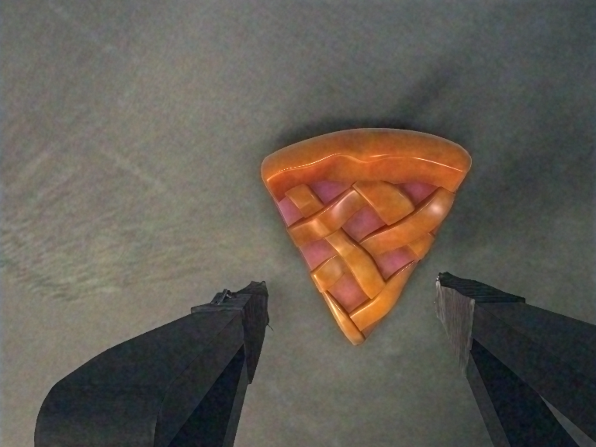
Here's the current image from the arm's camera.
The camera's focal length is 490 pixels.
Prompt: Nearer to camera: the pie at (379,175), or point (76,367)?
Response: the pie at (379,175)

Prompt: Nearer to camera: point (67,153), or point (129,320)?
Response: point (67,153)

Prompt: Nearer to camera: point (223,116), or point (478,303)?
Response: point (478,303)

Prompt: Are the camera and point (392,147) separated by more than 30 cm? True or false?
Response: false

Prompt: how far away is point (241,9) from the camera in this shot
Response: 13.0 cm

